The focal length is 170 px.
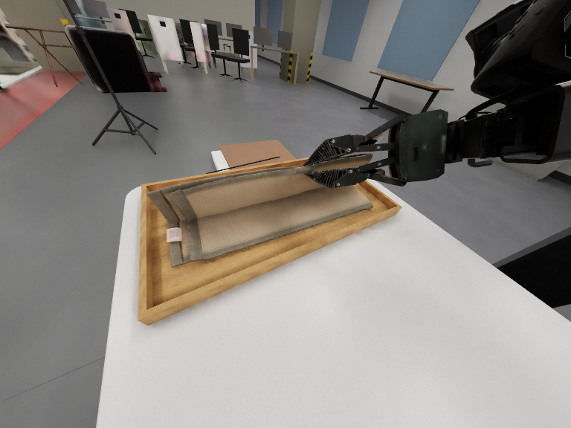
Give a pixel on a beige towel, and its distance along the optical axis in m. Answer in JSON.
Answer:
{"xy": [230, 214], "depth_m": 0.315}

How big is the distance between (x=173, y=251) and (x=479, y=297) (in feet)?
1.634

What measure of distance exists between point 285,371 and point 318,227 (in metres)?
0.219

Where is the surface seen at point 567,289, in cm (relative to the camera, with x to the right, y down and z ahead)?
(83.6, 22.3, 49.7)

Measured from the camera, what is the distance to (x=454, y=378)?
0.201m

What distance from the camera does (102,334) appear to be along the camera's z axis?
2.562 feet

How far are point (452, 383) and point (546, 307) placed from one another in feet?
0.848

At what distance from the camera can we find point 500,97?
19.6cm

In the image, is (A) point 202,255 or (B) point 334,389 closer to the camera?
(B) point 334,389

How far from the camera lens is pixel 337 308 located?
240mm

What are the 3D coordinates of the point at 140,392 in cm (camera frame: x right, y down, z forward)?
(-14.2, 17.5, 16.4)

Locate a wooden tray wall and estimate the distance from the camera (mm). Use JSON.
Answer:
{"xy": [146, 268], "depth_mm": 222}

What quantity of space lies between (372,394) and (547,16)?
40.0 cm

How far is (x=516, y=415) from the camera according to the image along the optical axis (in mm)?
185

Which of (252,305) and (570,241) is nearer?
(252,305)

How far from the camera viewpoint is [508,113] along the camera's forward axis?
13.8cm

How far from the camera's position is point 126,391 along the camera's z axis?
0.164 m

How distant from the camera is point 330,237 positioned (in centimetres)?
29.6

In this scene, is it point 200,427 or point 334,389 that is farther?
point 334,389
